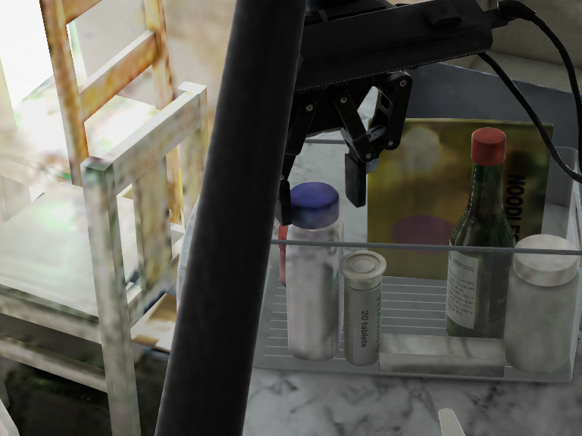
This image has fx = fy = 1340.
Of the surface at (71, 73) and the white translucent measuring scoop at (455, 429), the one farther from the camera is the surface at (71, 73).
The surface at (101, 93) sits 2.13 m from the camera.
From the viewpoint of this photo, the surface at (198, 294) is 0.35 m away.
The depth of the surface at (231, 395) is 0.34 m.
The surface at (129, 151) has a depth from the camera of 1.75 m.
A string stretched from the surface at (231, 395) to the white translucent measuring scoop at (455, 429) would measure 0.62 m.
